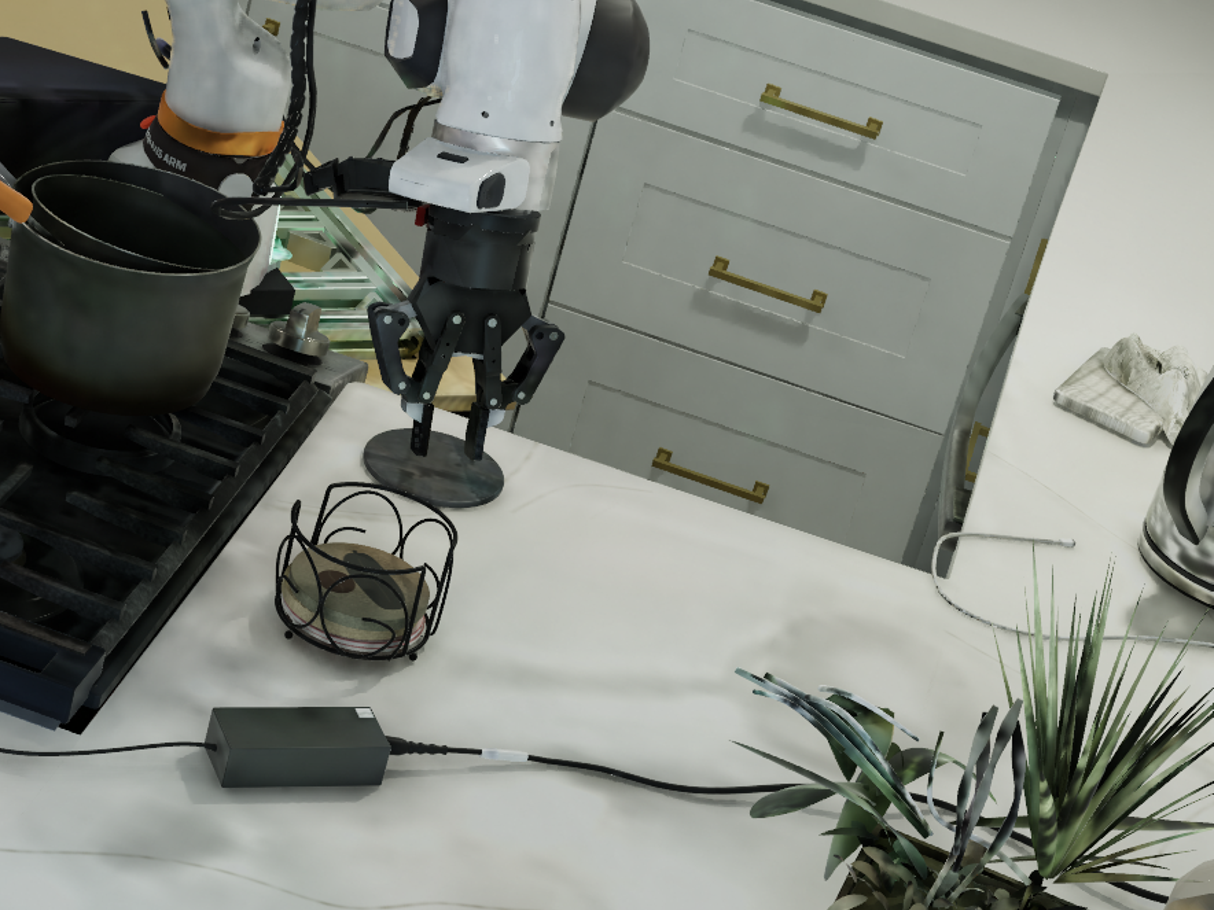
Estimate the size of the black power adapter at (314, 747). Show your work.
Physical size ≈ 12.0 cm
Edge pixels: (204, 747), (391, 747)
Apparent size = 391 − 204 = 187 px
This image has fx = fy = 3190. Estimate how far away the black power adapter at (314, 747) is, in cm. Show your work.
Depth = focal length × physical size / apparent size = 3190 × 12.0 / 187 = 204.7 cm
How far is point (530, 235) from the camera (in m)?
2.156
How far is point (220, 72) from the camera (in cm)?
286.1
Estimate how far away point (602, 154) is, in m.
3.916
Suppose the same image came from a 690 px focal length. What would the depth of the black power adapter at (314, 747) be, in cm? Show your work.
Depth = focal length × physical size / apparent size = 690 × 12.0 / 187 = 44.3 cm
